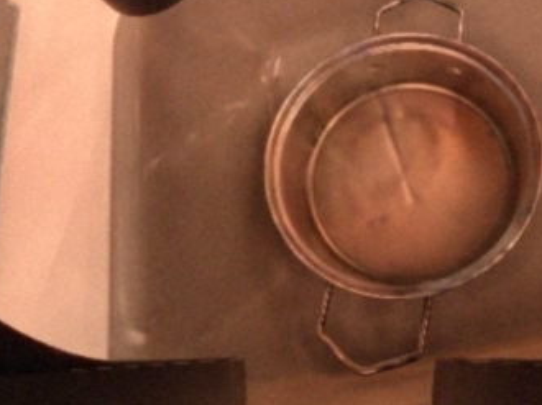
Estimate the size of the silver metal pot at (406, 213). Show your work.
Physical span ≈ 9.9 cm
Edges: (307, 266), (515, 78)
Span in the image = √((515 - 307)² + (266 - 78)²) = 280 px
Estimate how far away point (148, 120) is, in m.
0.169
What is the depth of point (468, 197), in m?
0.191
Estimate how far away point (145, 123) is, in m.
0.167
